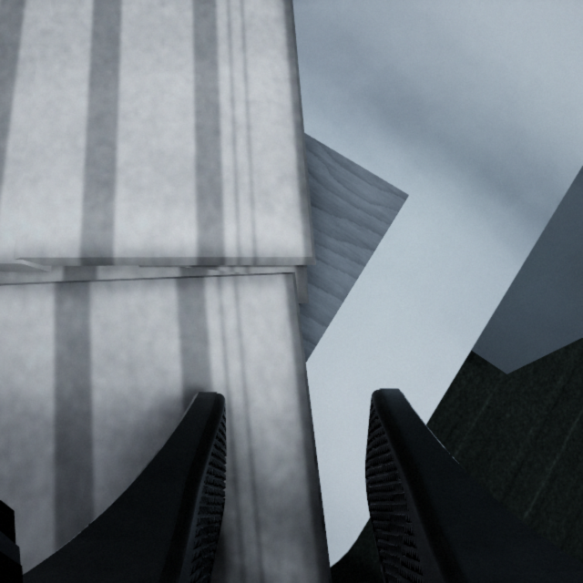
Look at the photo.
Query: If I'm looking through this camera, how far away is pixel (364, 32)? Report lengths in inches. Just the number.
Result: 12.9
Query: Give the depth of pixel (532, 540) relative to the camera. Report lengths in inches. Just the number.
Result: 3.4
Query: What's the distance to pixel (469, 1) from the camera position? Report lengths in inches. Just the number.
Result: 13.6
